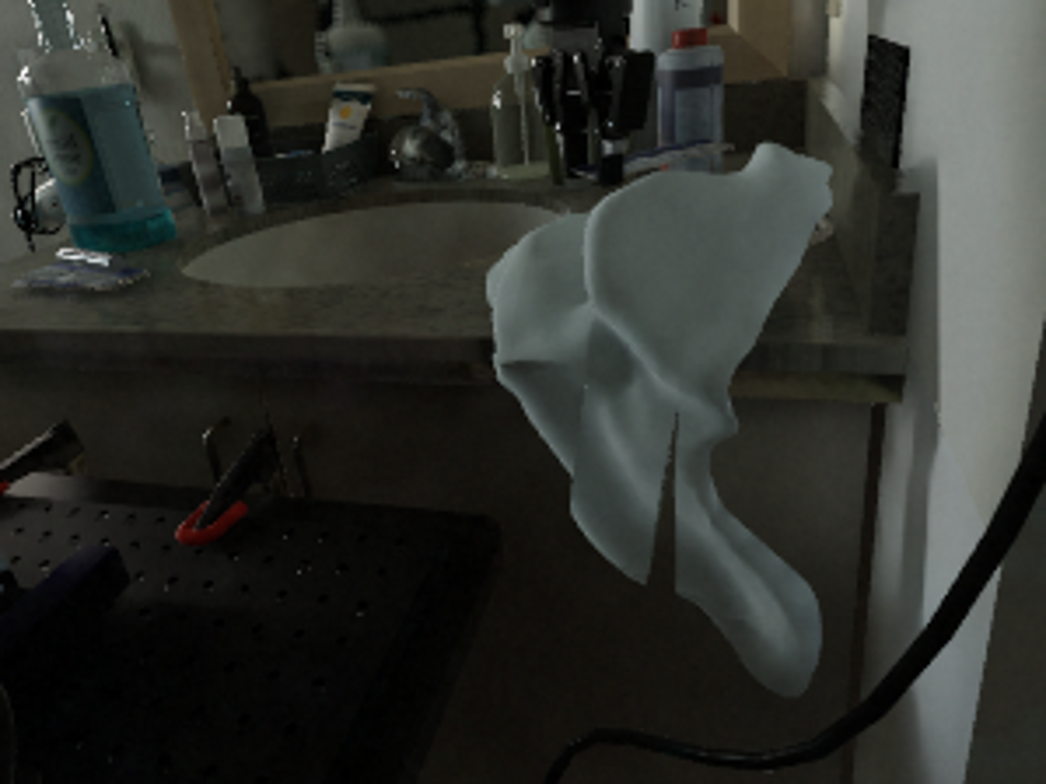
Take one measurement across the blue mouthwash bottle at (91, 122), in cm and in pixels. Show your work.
Real size ≈ 10.6 cm
Edges: (38, 138), (135, 109)
Apparent size = √((135 − 38)² + (138 − 109)²) = 101 px
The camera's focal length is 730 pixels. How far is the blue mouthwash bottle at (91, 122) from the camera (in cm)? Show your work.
Distance from the camera = focal length × real size / apparent size = 730 × 10.6 / 101 = 76.6 cm
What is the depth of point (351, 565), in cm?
43.0
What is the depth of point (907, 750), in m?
0.376
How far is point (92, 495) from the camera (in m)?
0.567
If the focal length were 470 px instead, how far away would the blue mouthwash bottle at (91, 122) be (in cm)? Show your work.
Distance from the camera = focal length × real size / apparent size = 470 × 10.6 / 101 = 49.3 cm
